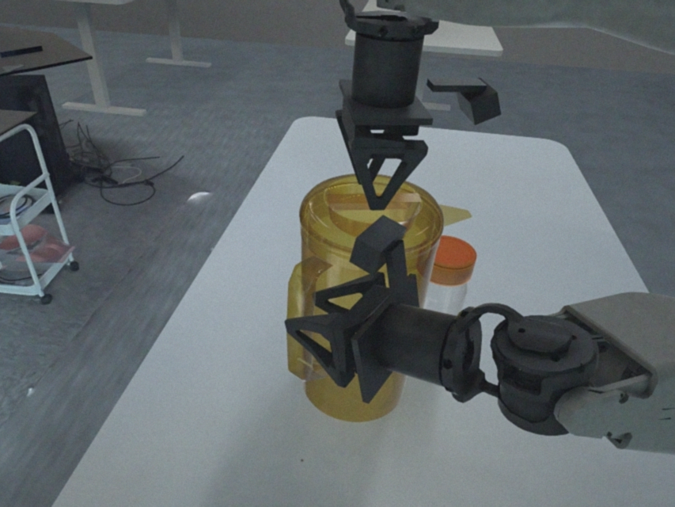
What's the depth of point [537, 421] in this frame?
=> Approximately 34.6 centimetres
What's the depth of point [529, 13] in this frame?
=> Approximately 28.0 centimetres
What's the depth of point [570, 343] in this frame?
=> Approximately 34.1 centimetres
